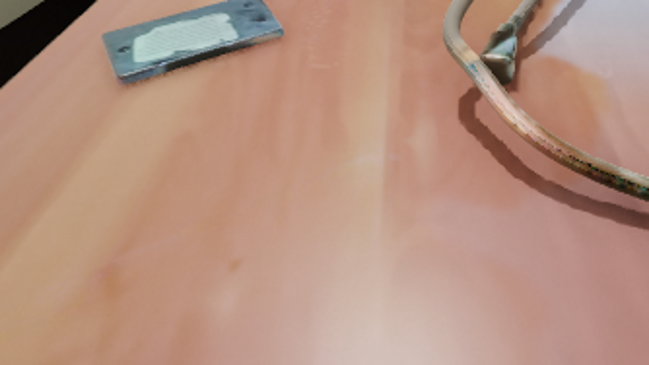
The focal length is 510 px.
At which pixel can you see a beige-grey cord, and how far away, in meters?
(500, 51), 0.208 meters

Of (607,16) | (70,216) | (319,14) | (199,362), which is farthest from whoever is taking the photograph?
(319,14)

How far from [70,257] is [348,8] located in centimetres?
18.8

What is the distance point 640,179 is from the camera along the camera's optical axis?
140mm

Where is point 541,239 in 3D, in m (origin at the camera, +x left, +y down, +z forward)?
(-0.067, 0.018, 0.150)

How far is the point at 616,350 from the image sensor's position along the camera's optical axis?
0.394 ft

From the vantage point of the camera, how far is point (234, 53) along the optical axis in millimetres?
275

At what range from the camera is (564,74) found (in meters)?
0.211

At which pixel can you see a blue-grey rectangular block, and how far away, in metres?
(160, 51), 0.277 metres

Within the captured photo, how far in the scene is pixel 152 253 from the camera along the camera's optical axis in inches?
7.12

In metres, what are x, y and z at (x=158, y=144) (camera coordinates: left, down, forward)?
(0.063, -0.016, 0.226)

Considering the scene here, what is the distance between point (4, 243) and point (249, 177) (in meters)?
0.079

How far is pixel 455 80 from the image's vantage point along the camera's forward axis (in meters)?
0.223

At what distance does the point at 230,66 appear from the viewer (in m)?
0.265

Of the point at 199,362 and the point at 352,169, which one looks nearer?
the point at 199,362

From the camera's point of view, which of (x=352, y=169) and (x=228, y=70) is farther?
(x=228, y=70)

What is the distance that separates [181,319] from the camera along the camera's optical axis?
0.159m

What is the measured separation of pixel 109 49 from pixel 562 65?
22.5 centimetres

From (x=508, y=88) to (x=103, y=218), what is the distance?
0.529 feet
